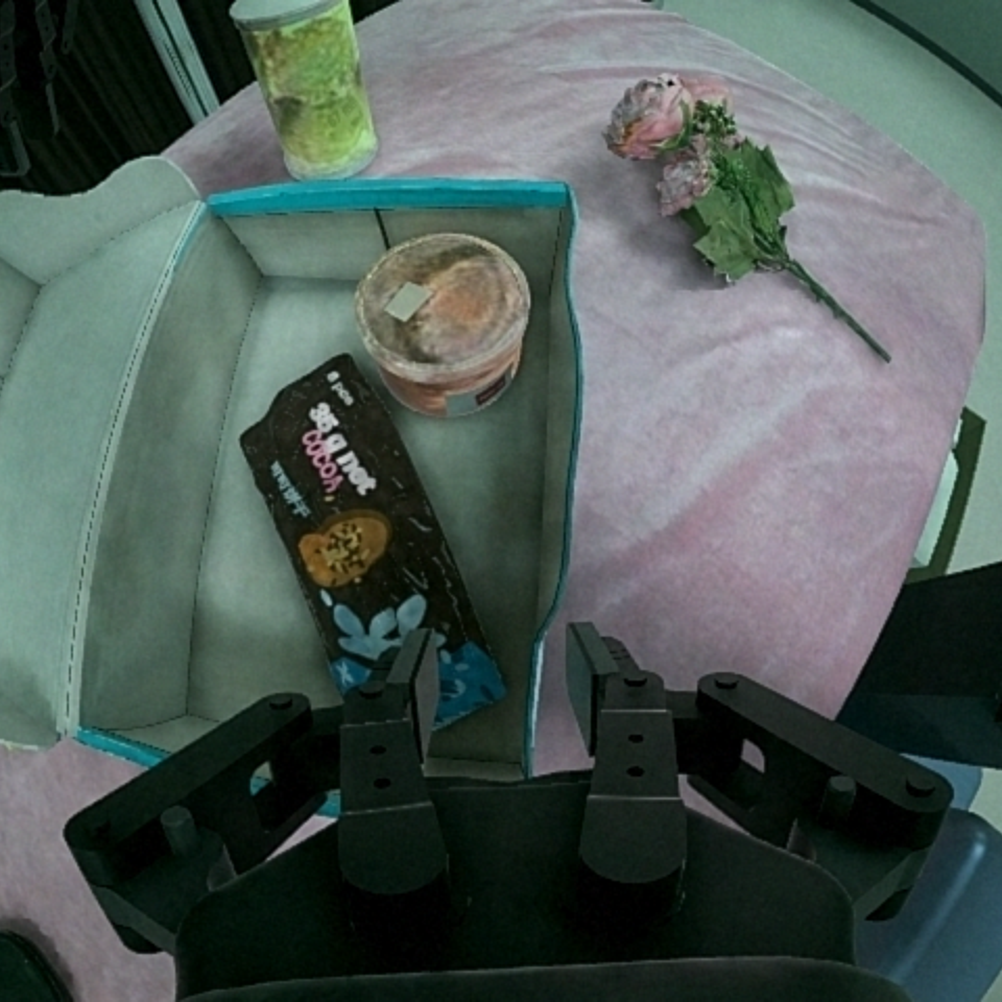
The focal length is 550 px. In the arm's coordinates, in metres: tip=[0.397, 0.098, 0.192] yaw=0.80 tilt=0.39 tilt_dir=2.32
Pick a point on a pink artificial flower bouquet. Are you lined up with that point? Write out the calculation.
Pink artificial flower bouquet: at (648, 122)
Spot straight below the gripper: (494, 656)
Gap right in the image ≈ 0.108 m
Gap up in the image ≈ 0.291 m
Image right, in the arm's axes = (cos(yaw), sin(yaw)) = (cos(0.80), sin(0.80)) = (0.697, 0.717)
Image up, in the arm's axes = (-sin(yaw), cos(yaw)) = (-0.717, 0.697)
Move = gap right × image right + gap up × image up = 0.108 × (0.697, 0.717) + 0.291 × (-0.717, 0.697) = (-0.133, 0.280) m
Target = tip + move = (0.397, 0.098) + (-0.133, 0.280) = (0.264, 0.378) m
Length of the move = √((-0.133)² + 0.280²) = 0.310 m
Lined up (within 0.02 m)? 0.310 ≥ 0.02, so no
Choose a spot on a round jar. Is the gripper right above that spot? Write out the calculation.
Round jar: at (458, 395)
Spot straight below the gripper: (494, 656)
Gap right in the image ≈ -0.013 m
Gap up in the image ≈ 0.131 m
Image right, in the arm's axes = (cos(yaw), sin(yaw)) = (cos(0.80), sin(0.80)) = (0.697, 0.717)
Image up, in the arm's axes = (-sin(yaw), cos(yaw)) = (-0.717, 0.697)
Move = gap right × image right + gap up × image up = -0.013 × (0.697, 0.717) + 0.131 × (-0.717, 0.697) = (-0.103, 0.082) m
Target = tip + move = (0.397, 0.098) + (-0.103, 0.082) = (0.294, 0.180) m
Length of the move = √((-0.103)² + 0.082²) = 0.132 m
Lined up (within 0.02 m)? 0.132 ≥ 0.02, so no
